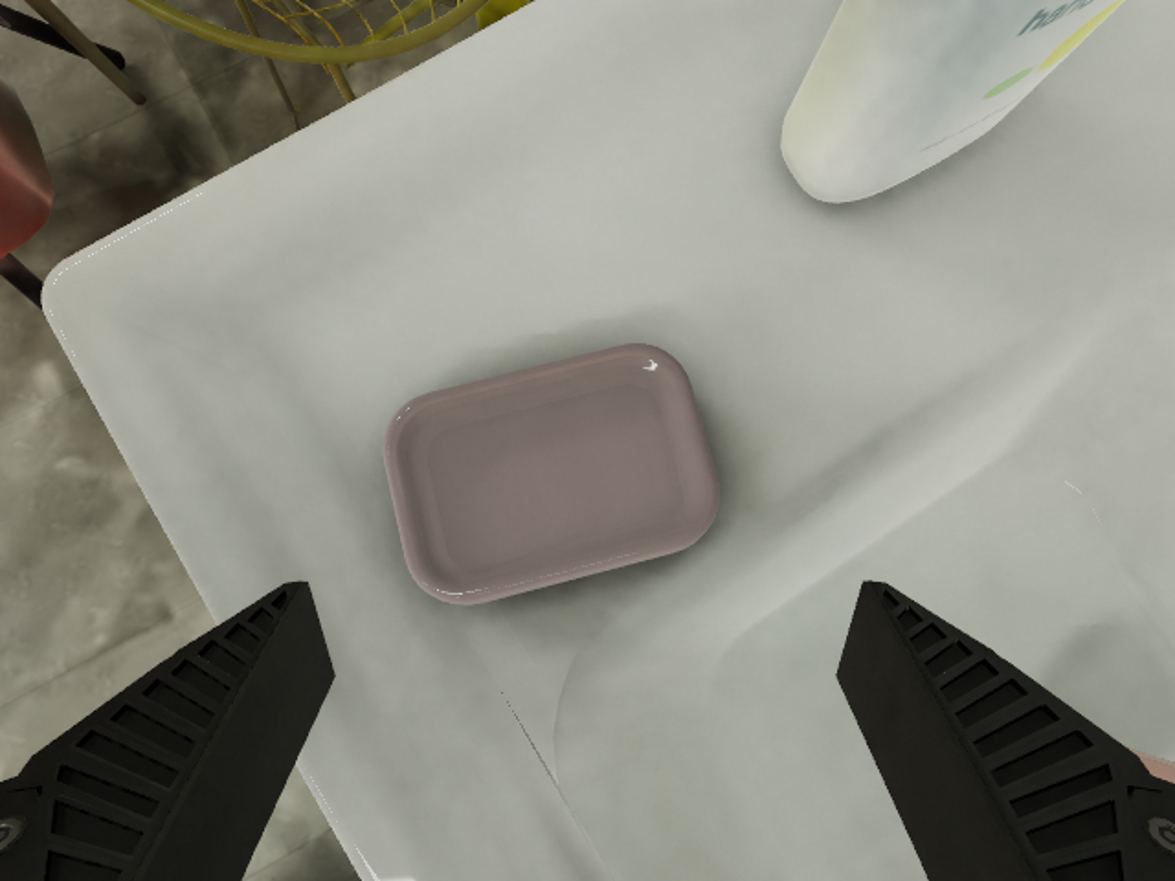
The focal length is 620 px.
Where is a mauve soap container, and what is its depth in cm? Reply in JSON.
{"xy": [474, 494], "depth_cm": 19.0}
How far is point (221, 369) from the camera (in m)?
0.22
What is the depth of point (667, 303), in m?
0.24
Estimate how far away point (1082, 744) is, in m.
0.09
